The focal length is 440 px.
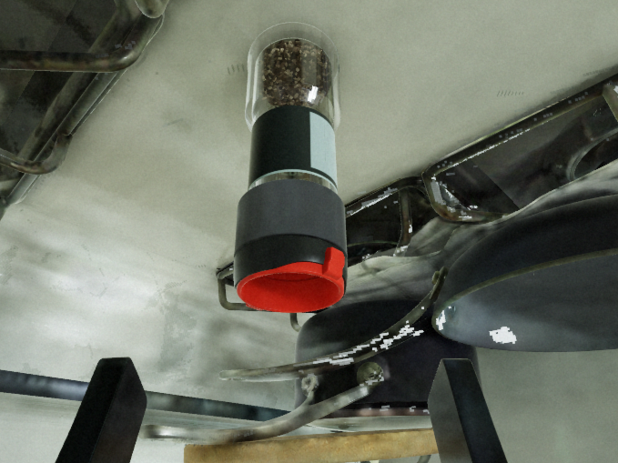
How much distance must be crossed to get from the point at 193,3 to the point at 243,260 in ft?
0.386

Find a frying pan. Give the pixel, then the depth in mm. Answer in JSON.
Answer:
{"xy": [597, 259], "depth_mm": 301}

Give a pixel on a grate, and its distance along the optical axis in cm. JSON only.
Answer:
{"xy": [363, 203], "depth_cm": 30.9}

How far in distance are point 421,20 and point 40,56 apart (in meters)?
0.155

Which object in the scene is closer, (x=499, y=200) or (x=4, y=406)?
(x=4, y=406)

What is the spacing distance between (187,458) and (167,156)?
0.181 metres

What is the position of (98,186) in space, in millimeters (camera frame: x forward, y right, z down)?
(297, -142, -31)

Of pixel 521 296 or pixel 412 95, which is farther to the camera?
pixel 521 296

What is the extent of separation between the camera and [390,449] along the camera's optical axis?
22.1 centimetres

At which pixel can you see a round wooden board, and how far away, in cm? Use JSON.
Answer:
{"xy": [352, 445], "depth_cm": 21.7}

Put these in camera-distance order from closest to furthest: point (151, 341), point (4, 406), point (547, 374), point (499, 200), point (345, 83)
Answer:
point (345, 83)
point (4, 406)
point (499, 200)
point (151, 341)
point (547, 374)

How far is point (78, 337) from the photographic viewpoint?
0.380 m

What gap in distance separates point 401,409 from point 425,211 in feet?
0.520

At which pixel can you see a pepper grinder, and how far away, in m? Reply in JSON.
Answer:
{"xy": [308, 264], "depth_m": 0.139}

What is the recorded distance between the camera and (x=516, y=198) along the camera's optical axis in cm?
36.2

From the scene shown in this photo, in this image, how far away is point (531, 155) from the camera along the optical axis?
31.3cm

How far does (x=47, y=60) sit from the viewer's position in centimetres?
16.7

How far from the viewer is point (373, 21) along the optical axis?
0.196 m

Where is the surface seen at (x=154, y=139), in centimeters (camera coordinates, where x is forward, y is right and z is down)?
(25.8, -9.1, -5.4)

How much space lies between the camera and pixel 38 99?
25.3cm

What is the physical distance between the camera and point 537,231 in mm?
227
